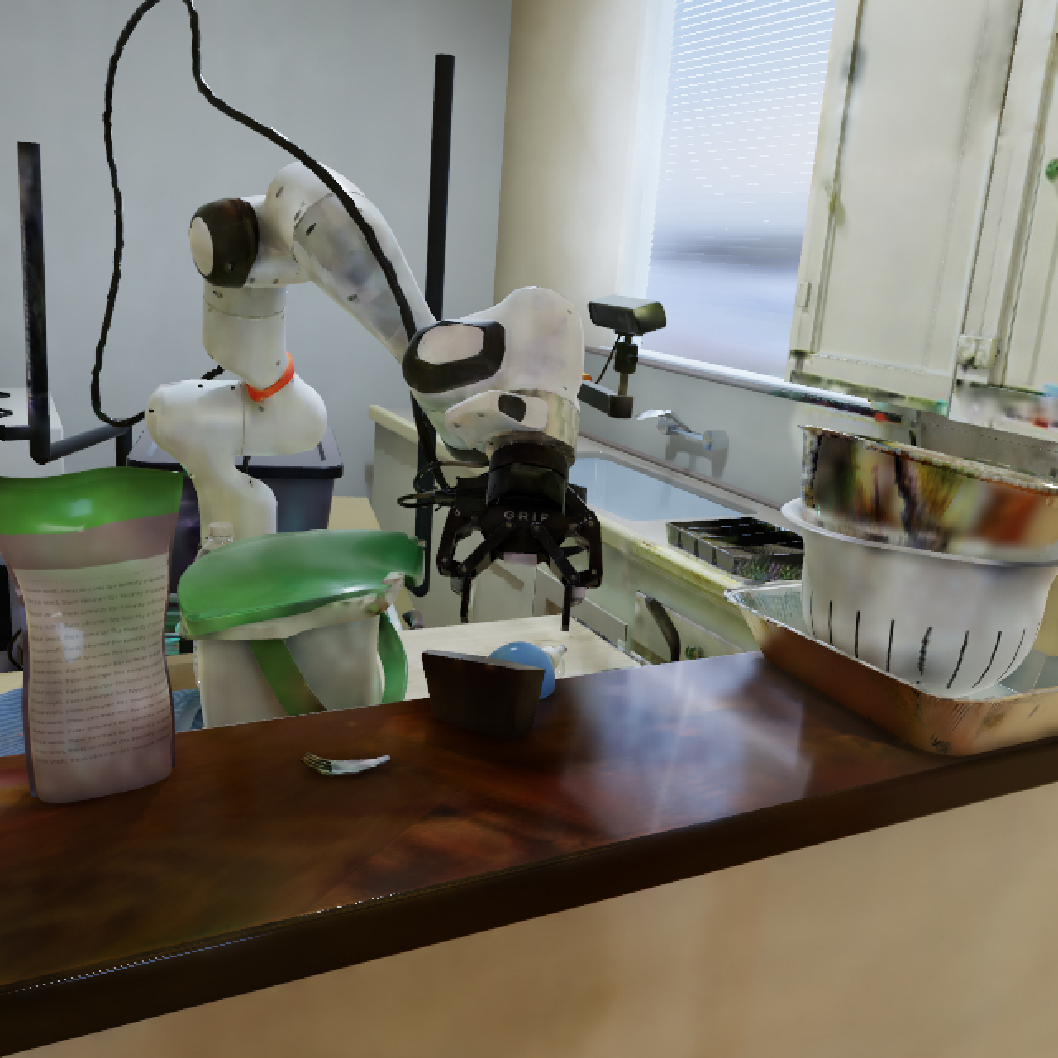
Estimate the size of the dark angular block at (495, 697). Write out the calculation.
Real span ≈ 9.2 cm
Edge pixels: (426, 682), (537, 706)
Apparent span = √((537 − 426)² + (706 − 682)²) = 114 px
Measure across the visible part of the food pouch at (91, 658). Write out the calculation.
Real span ≈ 21.9 cm
Edge pixels: (91, 469), (91, 798)
Apparent span = 798 − 469 = 329 px
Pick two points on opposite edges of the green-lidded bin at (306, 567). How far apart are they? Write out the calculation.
Real span ≈ 25.4 cm
Edge pixels: (177, 596), (424, 543)
Apparent span = √((424 − 177)² + (596 − 543)²) = 253 px
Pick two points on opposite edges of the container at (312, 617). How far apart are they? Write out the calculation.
Real span ≈ 17.9 cm
Edge pixels: (181, 636), (388, 607)
Apparent span = √((388 − 181)² + (636 − 607)²) = 209 px
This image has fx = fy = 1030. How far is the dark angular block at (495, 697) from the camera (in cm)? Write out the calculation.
Distance = focal length × real span ÷ apparent span = 1030 × 9.2 ÷ 114 = 83.1 cm
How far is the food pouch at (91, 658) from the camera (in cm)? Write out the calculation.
Distance = focal length × real span ÷ apparent span = 1030 × 21.9 ÷ 329 = 68.6 cm
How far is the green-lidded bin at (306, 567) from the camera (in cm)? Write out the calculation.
Distance = focal length × real span ÷ apparent span = 1030 × 25.4 ÷ 253 = 103.4 cm
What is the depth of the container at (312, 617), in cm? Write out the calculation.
Distance = focal length × real span ÷ apparent span = 1030 × 17.9 ÷ 209 = 88.2 cm
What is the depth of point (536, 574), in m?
2.542
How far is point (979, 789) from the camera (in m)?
0.843
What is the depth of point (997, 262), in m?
1.541
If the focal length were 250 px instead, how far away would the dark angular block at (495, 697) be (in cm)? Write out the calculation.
Distance = focal length × real span ÷ apparent span = 250 × 9.2 ÷ 114 = 20.2 cm
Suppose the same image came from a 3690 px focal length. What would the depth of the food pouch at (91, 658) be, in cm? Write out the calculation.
Distance = focal length × real span ÷ apparent span = 3690 × 21.9 ÷ 329 = 245.6 cm
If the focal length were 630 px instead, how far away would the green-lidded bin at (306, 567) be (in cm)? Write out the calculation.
Distance = focal length × real span ÷ apparent span = 630 × 25.4 ÷ 253 = 63.2 cm
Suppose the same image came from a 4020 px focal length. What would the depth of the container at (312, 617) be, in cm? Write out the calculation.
Distance = focal length × real span ÷ apparent span = 4020 × 17.9 ÷ 209 = 344.3 cm
